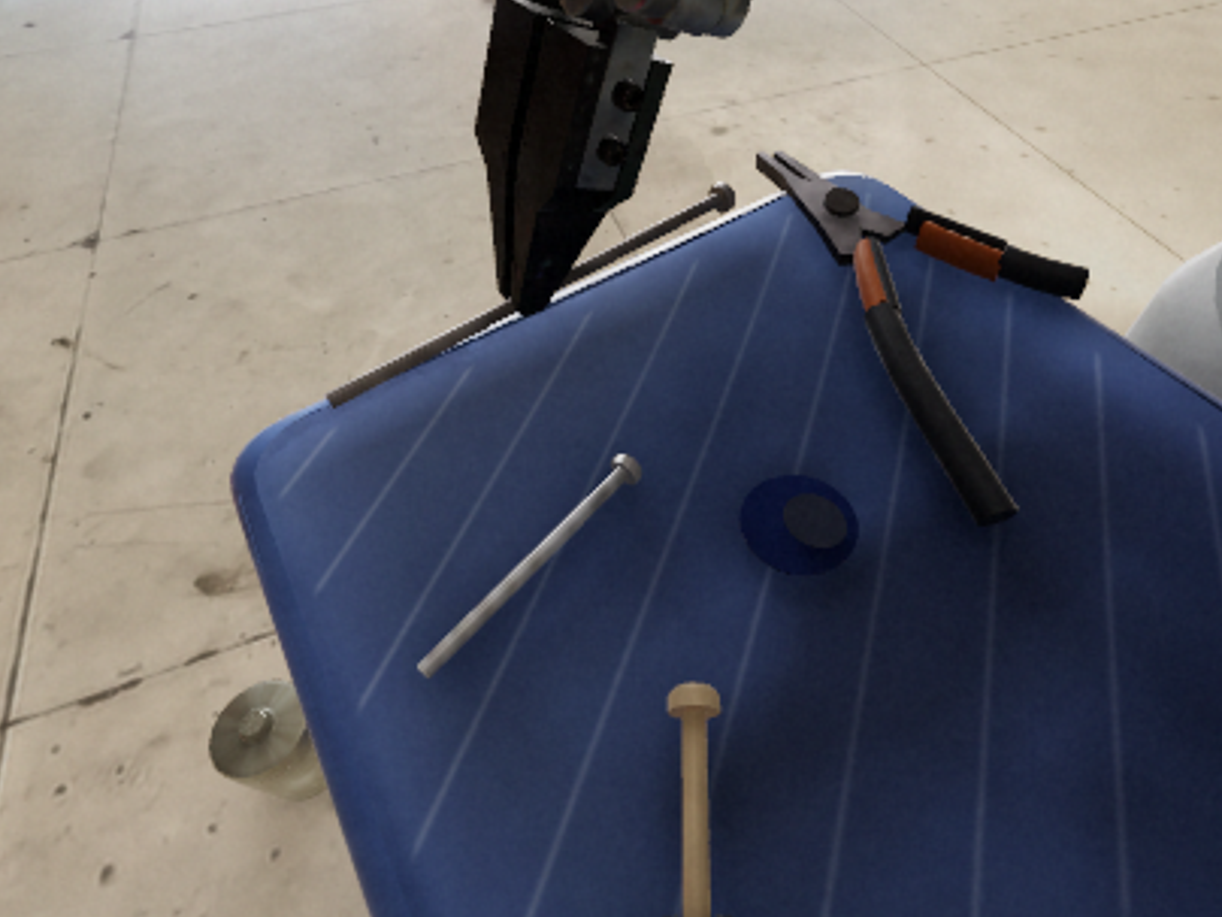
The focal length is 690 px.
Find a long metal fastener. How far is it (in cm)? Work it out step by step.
Pixel: (506, 307)
Endpoints: (327, 402), (514, 306)
Span in the image = sqrt((514 - 327)**2 + (402 - 306)**2) = 210 px
True span ~ 4.4 cm
Depth = focal length * true span / span in the image = 690 * 4.4 / 210 = 14.5 cm
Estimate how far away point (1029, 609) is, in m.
0.148
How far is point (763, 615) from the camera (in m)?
0.150
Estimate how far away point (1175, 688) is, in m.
0.138
